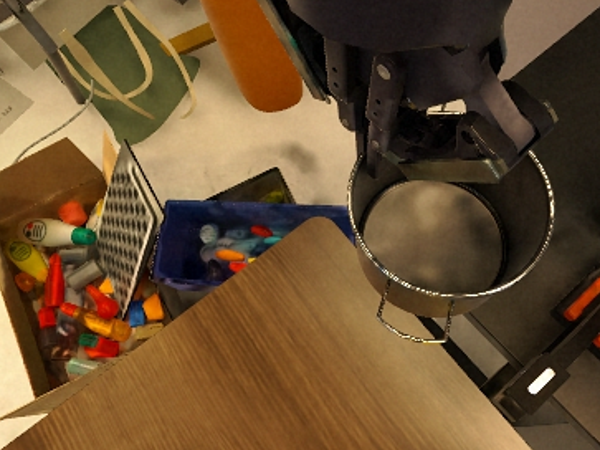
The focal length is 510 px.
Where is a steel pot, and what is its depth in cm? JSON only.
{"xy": [458, 250], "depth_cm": 29.8}
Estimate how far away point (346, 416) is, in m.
0.350
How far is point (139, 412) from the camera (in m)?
0.368
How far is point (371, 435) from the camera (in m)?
0.343
